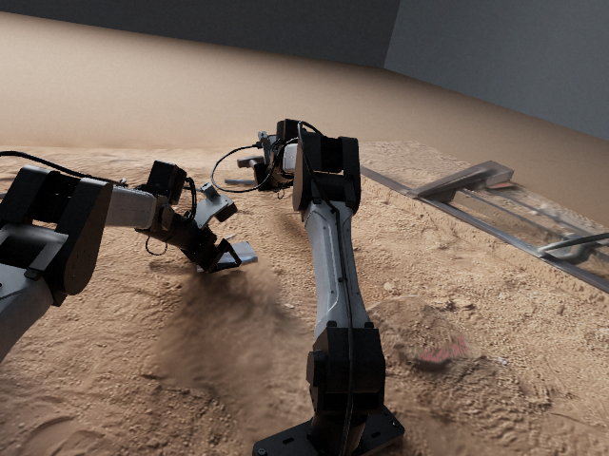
- For my depth test, please say which of pixel x=85, y=192 and pixel x=202, y=228 is the farther object.
- Pixel x=202, y=228 is deeper.
- For my depth test, please say which of pixel x=119, y=184 and pixel x=316, y=412 is the farther object.
- Pixel x=119, y=184 is deeper.
- For my depth test, please say which of pixel x=319, y=218 and pixel x=29, y=286 is the farther object.
- Pixel x=319, y=218 is deeper.
